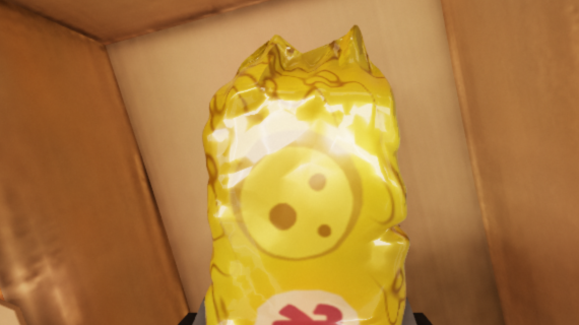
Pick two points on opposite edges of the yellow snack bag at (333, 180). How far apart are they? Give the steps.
Physical span ≈ 5.7 cm
Edge pixels: (208, 182), (404, 180)
Apparent span = √((404 - 208)² + (182 - 180)²) = 196 px
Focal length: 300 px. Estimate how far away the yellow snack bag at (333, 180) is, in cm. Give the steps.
Depth = focal length × physical span / apparent span = 300 × 5.7 / 196 = 8.7 cm
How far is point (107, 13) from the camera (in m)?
0.183
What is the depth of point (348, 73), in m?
0.094
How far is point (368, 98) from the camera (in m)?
0.085
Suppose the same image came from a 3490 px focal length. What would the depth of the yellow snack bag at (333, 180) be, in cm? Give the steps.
Depth = focal length × physical span / apparent span = 3490 × 5.7 / 196 = 101.5 cm
